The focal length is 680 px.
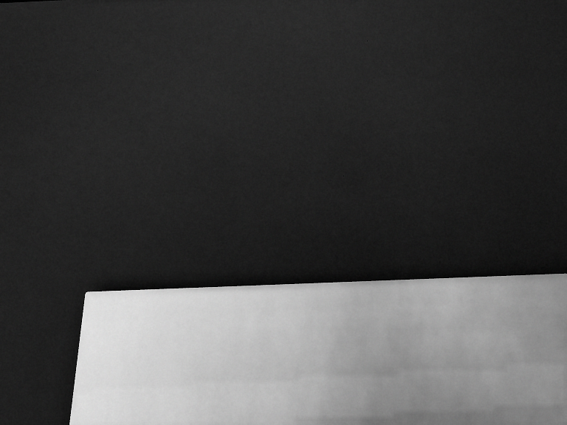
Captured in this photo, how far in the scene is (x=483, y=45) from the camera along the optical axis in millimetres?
282

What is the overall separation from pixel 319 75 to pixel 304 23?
0.099 ft

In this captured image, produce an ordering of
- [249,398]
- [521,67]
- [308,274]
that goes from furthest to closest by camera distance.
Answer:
[521,67]
[308,274]
[249,398]

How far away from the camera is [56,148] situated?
256mm

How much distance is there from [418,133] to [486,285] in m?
0.07

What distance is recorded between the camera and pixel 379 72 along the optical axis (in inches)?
10.81

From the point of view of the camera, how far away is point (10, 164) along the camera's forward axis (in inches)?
9.91

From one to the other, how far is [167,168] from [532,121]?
139mm

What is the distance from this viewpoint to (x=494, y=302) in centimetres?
21.5

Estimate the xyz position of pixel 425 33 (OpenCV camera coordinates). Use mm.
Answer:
(59, -75, 286)

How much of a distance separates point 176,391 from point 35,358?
4.8 cm

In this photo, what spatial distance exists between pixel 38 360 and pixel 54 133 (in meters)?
0.09

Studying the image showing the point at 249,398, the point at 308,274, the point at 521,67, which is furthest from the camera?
the point at 521,67

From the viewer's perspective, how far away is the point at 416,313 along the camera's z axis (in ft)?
0.70

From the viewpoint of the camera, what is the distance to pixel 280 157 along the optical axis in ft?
0.83

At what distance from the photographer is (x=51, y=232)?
0.24m

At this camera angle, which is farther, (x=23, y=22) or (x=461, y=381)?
(x=23, y=22)

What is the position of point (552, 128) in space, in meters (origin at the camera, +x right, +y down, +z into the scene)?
(0.102, -0.032, 0.259)

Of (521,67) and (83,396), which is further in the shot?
(521,67)

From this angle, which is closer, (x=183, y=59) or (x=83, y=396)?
(x=83, y=396)

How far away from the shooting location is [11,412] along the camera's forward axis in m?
0.20

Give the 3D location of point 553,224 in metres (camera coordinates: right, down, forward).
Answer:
(0.094, 0.004, 0.238)

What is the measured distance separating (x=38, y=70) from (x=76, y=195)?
0.07 m
